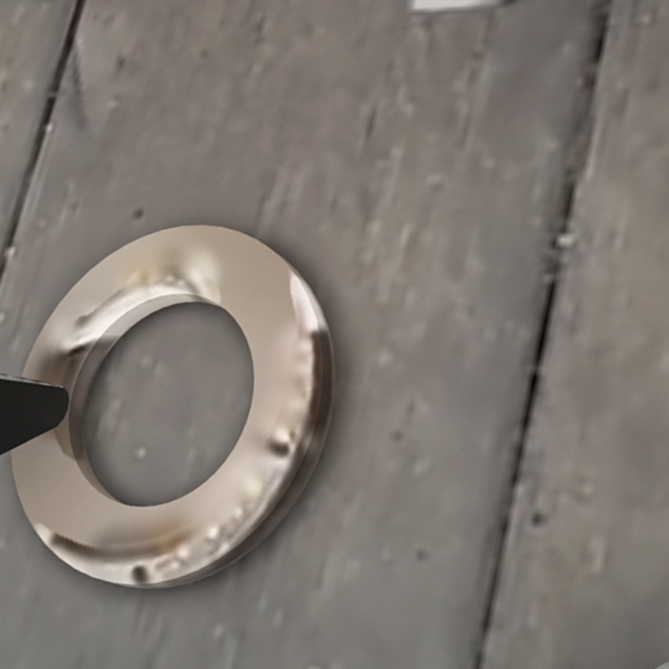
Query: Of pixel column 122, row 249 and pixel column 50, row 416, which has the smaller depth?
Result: pixel column 50, row 416
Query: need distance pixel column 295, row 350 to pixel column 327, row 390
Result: ~1.4 cm
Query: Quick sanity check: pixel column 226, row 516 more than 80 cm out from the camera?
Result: no
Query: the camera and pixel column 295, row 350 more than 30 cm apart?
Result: yes
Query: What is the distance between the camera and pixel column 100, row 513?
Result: ~38.3 cm
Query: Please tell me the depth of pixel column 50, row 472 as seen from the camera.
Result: ~39.6 cm
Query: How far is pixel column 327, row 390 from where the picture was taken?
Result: ~36.5 cm
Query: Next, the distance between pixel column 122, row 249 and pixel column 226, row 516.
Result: ~9.3 cm
